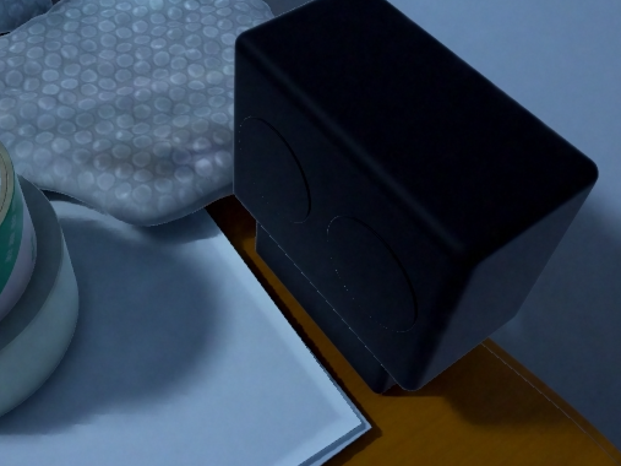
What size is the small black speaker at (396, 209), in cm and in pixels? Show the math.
True size ≈ 14.1 cm
Endpoints: (234, 82), (521, 306)
Apparent size = sqrt((521 - 234)^2 + (306 - 82)^2) = 364 px
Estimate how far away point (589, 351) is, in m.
0.462
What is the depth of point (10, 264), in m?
0.285
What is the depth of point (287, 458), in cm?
30.8
